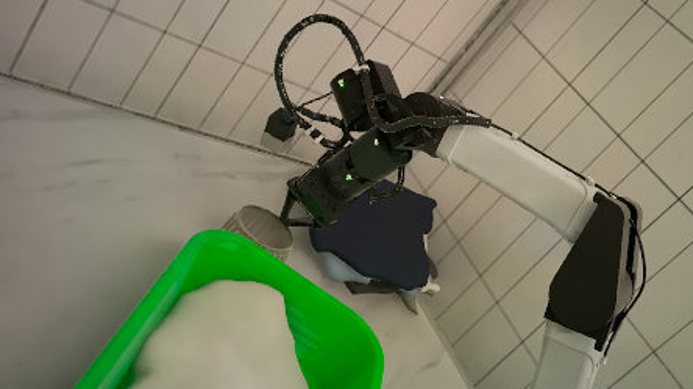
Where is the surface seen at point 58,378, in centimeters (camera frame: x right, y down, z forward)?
(-26.2, 16.9, 62.6)

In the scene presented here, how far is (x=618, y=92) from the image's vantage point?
3.302 ft

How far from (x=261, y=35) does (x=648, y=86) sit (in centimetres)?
60.7

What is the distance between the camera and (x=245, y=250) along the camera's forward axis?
780mm

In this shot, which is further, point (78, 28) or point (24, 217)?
point (78, 28)

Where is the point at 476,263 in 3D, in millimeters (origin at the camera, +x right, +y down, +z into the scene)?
(233, 123, 1155)

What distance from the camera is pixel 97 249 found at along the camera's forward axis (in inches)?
30.54

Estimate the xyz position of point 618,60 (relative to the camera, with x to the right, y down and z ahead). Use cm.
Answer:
(43.5, -21.5, 101.8)

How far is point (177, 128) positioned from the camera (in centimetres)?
109.5

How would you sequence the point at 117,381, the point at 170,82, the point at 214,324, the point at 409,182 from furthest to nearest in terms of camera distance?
the point at 409,182
the point at 170,82
the point at 214,324
the point at 117,381

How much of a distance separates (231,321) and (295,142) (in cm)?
57.5

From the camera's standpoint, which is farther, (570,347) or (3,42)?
(3,42)

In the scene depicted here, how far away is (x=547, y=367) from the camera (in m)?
0.630

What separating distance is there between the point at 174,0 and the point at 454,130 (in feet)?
1.632

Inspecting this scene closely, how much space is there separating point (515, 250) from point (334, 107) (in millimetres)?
423

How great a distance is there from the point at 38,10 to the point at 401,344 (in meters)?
0.683

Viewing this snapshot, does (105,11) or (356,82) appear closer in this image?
(356,82)

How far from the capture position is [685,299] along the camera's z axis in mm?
871

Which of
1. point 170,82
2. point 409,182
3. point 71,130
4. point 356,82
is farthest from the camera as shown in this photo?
point 409,182

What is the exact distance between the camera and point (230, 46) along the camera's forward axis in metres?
1.048

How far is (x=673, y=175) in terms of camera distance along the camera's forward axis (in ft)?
3.006

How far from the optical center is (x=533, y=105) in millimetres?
1126

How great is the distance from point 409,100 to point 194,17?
17.08 inches
